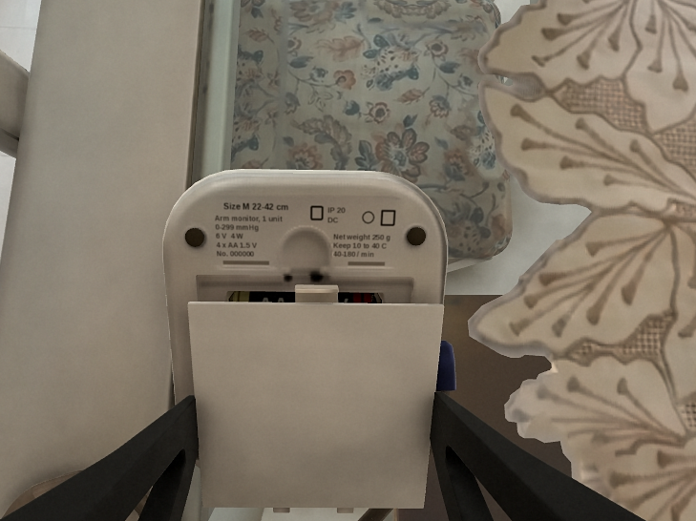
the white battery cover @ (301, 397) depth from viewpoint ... 10.6 cm
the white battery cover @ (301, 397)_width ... 7.1 cm
